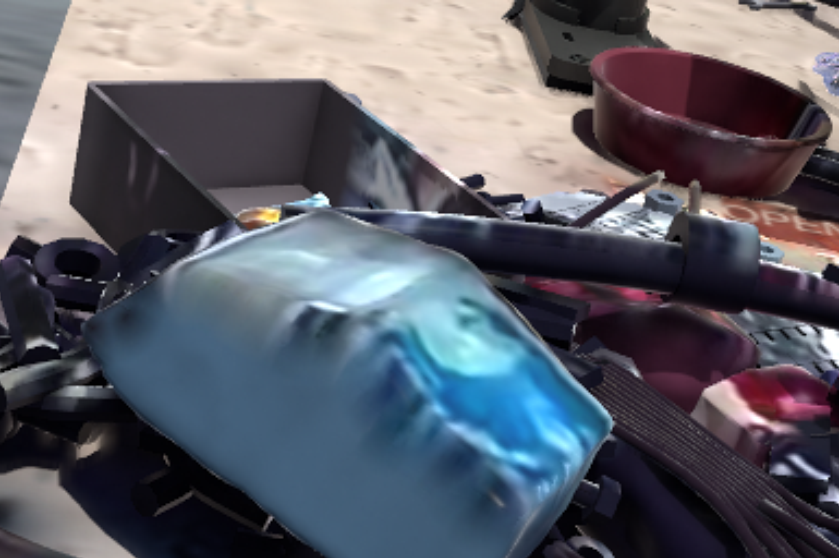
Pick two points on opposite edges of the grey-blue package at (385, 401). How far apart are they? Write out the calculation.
Actual size ≈ 12.7 cm
Opposite edges: (192, 253), (551, 528)
Size in pixels = sqrt((551 - 192)^2 + (528 - 253)^2) = 452 px
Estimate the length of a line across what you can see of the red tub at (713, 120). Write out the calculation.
Actual size ≈ 10.9 cm
Opposite edges: (595, 96), (812, 151)
Size in pixels = sqrt((812 - 595)^2 + (151 - 96)^2) = 224 px
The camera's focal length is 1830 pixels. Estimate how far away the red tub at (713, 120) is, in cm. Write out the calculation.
Distance from the camera = focal length * actual size / size in pixels = 1830 * 10.9 / 224 = 89.0 cm
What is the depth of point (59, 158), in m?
0.782
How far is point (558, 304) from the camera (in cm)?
63.3
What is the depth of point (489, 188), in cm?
84.8
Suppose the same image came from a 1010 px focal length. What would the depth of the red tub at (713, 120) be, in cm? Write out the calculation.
Distance from the camera = focal length * actual size / size in pixels = 1010 * 10.9 / 224 = 49.1 cm
